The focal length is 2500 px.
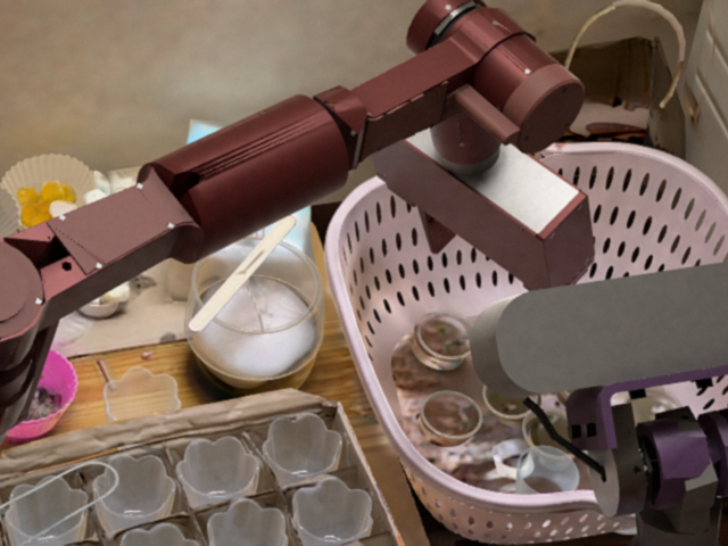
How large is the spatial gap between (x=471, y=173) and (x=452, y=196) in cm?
3.5

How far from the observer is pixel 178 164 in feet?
4.381

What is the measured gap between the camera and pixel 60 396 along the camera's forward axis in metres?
1.743

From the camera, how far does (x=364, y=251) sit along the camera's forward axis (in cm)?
178.8

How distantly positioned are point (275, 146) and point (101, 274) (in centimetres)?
12.6

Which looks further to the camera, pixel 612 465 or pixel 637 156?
pixel 637 156

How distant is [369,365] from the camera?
1658 millimetres

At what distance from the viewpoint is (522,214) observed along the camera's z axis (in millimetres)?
1580

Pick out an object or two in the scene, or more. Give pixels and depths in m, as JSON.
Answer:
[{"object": "small clear round cup", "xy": [441, 422], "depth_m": 1.760}]

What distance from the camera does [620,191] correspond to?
1.843m

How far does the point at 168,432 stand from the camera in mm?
1665

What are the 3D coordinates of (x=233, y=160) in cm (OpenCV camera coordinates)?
(-7.0, -6.0, 134.5)

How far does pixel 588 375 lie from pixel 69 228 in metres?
0.381

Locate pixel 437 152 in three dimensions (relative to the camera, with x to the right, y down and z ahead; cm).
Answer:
(4.7, -7.7, 161.2)

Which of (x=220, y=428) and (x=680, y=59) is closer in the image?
(x=220, y=428)

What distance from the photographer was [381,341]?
1.815m

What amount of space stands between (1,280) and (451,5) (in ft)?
1.132

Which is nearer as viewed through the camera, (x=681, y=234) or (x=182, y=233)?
(x=182, y=233)
